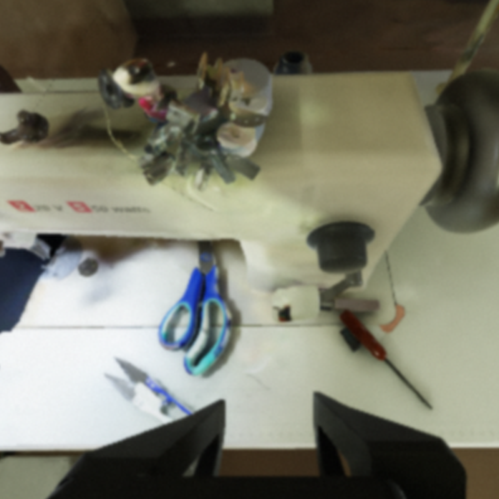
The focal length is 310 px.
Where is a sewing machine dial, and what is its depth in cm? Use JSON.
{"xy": [339, 237], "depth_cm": 23.0}
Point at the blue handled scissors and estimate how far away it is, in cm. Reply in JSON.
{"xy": [204, 256], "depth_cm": 38.8}
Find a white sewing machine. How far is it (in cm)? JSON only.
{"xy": [387, 151], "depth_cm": 18.4}
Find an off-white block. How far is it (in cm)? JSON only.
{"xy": [289, 302], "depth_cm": 29.6}
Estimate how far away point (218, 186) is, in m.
0.19
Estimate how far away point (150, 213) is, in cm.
22.2
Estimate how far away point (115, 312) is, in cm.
36.9
